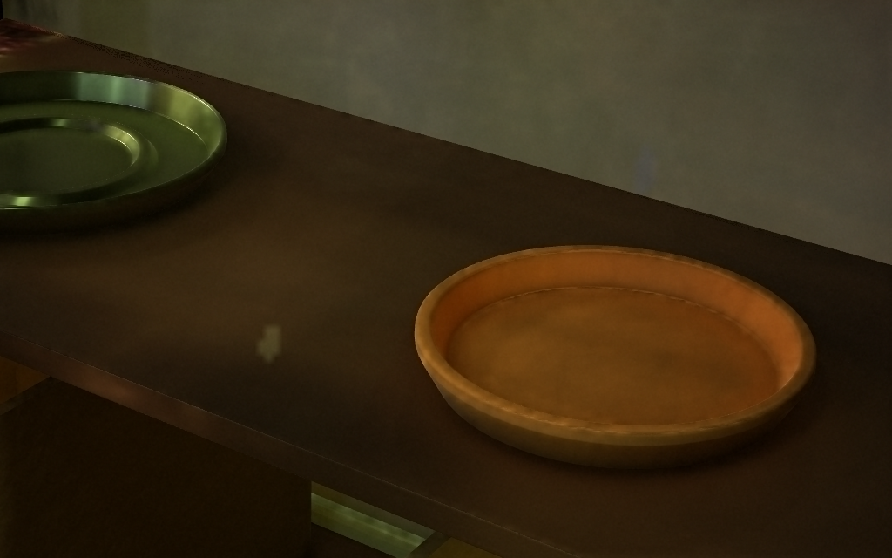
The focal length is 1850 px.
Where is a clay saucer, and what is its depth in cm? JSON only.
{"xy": [704, 360], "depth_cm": 84.7}
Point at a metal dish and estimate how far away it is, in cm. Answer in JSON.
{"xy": [58, 163], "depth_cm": 103.5}
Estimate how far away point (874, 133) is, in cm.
94.6
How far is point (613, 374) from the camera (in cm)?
83.2
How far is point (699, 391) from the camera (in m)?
0.821
